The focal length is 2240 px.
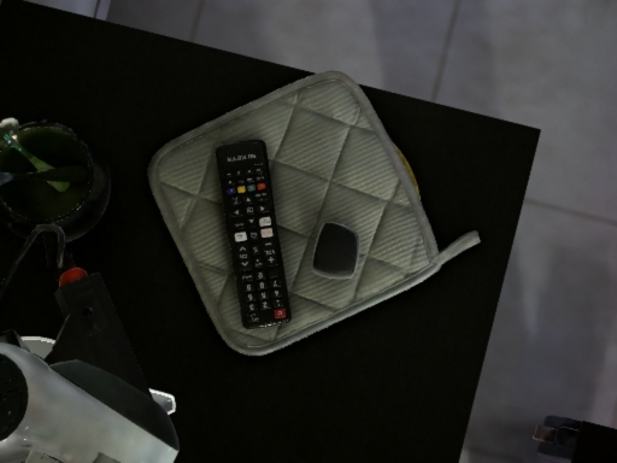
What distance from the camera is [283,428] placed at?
1985 millimetres

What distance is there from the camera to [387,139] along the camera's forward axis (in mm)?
1996

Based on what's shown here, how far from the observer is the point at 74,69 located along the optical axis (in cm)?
202.1

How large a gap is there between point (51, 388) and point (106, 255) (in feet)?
1.421

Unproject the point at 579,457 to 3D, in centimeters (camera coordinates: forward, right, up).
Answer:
(260.4, 31.5, -26.3)

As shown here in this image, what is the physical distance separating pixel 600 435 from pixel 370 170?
73.9cm

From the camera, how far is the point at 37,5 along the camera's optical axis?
2027 mm

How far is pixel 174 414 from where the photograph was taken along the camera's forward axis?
1986mm

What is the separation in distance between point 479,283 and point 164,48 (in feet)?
1.161

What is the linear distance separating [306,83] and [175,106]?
4.77 inches

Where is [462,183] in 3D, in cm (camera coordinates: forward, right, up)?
(201.1, 13.8, 4.3)

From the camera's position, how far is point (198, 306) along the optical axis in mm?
1997

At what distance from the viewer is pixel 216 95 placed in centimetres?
201.9

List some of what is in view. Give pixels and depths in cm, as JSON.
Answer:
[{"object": "black block", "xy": [340, 247], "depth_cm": 193.1}, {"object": "silver spoon", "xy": [11, 141], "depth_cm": 190.1}, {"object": "black remote control", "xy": [244, 236], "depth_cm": 196.4}]

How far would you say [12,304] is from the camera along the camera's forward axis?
199.6 centimetres
